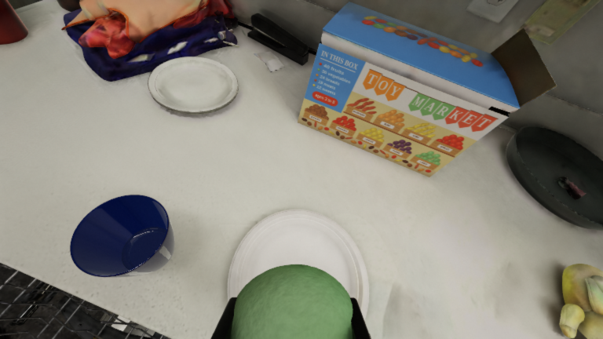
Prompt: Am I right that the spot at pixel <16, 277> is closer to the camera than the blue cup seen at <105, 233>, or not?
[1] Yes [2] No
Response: [2] No

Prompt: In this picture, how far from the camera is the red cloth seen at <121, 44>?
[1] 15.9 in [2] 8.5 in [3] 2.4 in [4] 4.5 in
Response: [1] 15.9 in

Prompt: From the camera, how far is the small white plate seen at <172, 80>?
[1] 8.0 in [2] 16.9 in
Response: [2] 16.9 in

